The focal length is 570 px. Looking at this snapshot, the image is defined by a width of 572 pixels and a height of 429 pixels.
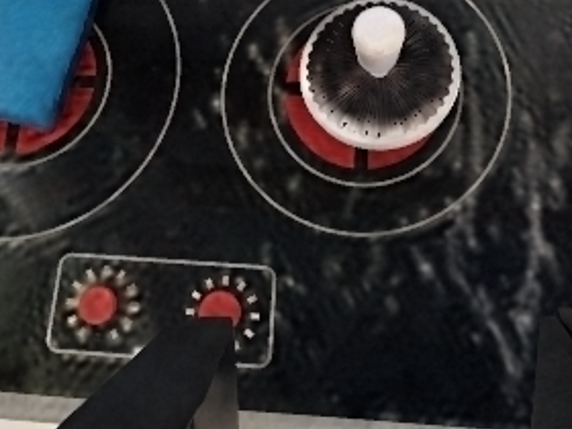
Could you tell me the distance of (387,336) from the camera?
164 mm

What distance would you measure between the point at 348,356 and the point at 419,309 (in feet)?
0.080

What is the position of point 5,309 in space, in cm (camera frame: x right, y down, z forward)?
(-8.4, 2.8, 18.2)

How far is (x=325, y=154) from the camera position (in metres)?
0.174

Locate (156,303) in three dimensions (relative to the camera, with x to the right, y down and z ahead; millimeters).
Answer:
(-37, 26, 175)

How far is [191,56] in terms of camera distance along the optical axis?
0.607ft

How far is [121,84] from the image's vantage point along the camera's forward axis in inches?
7.37

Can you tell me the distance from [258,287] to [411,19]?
89mm

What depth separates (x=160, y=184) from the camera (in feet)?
0.591

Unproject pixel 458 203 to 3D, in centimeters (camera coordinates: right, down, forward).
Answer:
(5.2, -0.4, 16.6)

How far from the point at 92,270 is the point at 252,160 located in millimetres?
59

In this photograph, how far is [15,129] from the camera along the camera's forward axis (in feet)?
0.624

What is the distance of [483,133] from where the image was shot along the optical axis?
16.7cm

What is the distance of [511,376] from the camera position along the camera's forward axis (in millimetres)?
157

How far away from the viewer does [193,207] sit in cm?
17.8
